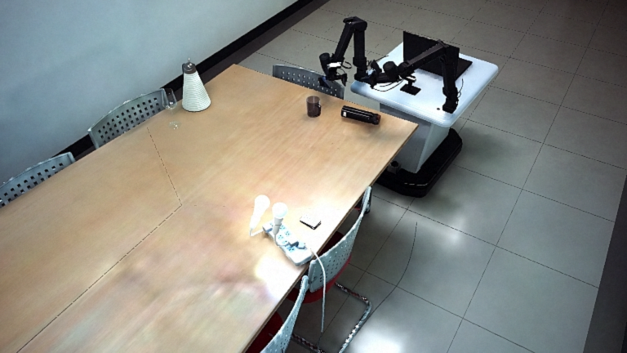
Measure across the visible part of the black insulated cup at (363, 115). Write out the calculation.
Actual size: about 22.8 cm
Endpoints: (341, 110), (380, 120)
Size in pixels = sqrt((380 - 341)^2 + (120 - 110)^2) = 40 px
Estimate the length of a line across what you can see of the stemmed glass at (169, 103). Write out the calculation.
Actual size: about 23.1 cm
Endpoints: (166, 88), (175, 129)
Size in pixels = sqrt((175 - 166)^2 + (129 - 88)^2) = 42 px
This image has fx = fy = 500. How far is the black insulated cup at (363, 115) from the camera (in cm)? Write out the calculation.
Depth = focal length * actual size / size in pixels = 500 * 22.8 / 40 = 285.0 cm
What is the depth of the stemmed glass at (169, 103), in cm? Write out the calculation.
Depth = focal length * actual size / size in pixels = 500 * 23.1 / 42 = 275.0 cm
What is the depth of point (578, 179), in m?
3.56
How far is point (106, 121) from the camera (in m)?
2.77
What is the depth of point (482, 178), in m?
3.57
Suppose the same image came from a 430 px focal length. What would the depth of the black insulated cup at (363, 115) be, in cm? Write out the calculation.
Depth = focal length * actual size / size in pixels = 430 * 22.8 / 40 = 245.1 cm
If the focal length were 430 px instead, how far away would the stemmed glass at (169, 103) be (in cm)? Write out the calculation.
Depth = focal length * actual size / size in pixels = 430 * 23.1 / 42 = 236.5 cm
